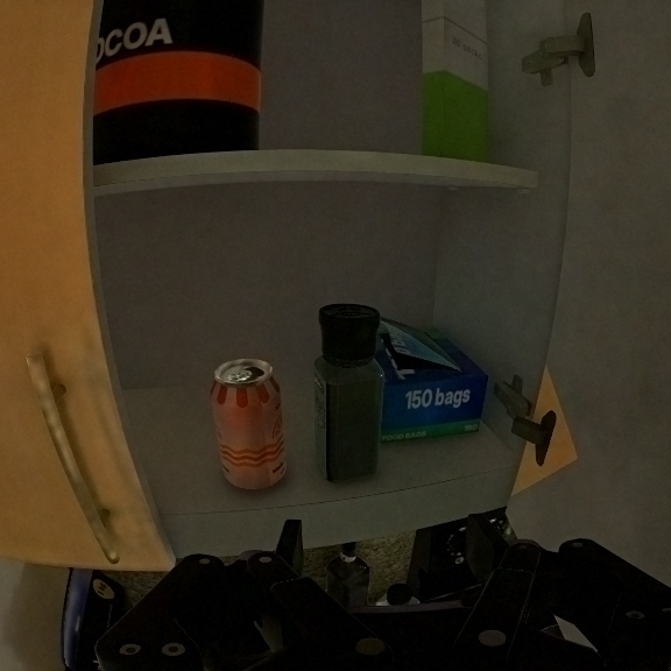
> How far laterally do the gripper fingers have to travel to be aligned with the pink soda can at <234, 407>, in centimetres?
left: 11.3
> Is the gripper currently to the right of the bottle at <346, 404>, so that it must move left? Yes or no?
yes
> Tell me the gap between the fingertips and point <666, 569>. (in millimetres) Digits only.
195
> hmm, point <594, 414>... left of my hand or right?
right
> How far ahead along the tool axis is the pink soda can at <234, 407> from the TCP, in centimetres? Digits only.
16.4
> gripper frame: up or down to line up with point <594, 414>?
up
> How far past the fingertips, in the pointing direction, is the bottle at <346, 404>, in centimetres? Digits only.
19.2
